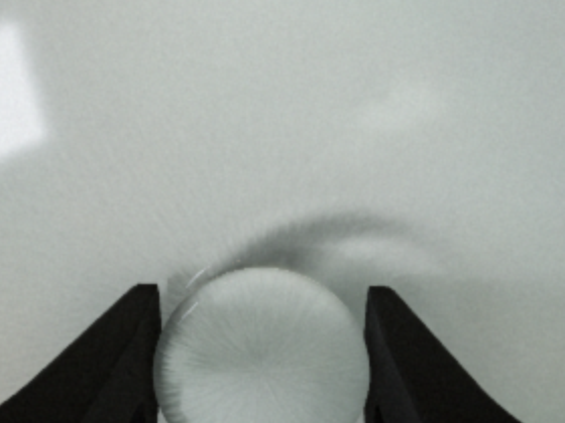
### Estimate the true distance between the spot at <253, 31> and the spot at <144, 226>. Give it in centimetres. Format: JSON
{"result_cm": 3.0}

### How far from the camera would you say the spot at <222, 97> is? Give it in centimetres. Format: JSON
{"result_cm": 11.2}

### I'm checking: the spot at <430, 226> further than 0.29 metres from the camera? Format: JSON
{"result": false}

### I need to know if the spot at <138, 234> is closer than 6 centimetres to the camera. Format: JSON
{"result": false}

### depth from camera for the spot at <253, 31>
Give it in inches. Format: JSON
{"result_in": 4.4}

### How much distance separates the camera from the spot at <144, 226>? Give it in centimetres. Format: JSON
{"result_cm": 11.6}

